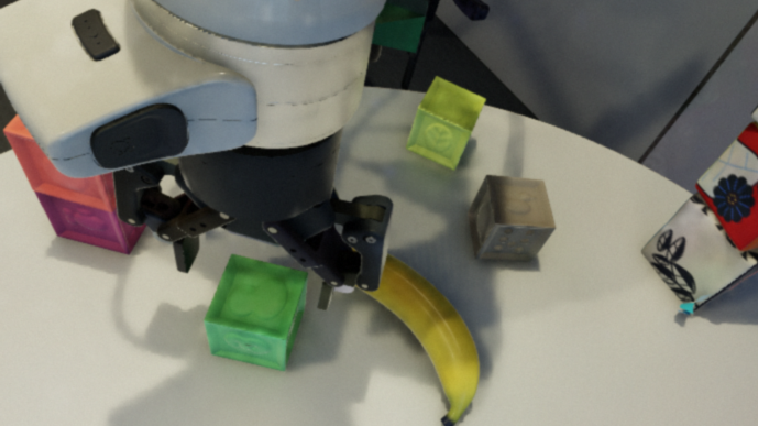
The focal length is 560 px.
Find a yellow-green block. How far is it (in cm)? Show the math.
Position in the image: (432, 122)
Opposite edges: (427, 158), (460, 86)
Size in the image = √((460 - 427)² + (158 - 86)²) = 79 px
Real size ≈ 7.4 cm
Distance = focal length · real size / size in the image = 560 · 7.4 / 79 = 52.5 cm
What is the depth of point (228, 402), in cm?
38.4
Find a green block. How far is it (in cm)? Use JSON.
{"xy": [246, 301], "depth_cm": 37.0}
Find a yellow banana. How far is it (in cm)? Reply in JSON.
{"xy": [456, 359], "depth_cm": 40.5}
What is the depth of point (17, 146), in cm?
34.0
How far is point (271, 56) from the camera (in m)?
0.18
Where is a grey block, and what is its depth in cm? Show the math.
Position in the image: (518, 235)
Opposite edges: (509, 260), (514, 177)
Size in the image = √((514 - 509)² + (260 - 177)²) = 83 px
Real size ≈ 7.4 cm
Distance = focal length · real size / size in the image = 560 · 7.4 / 83 = 49.9 cm
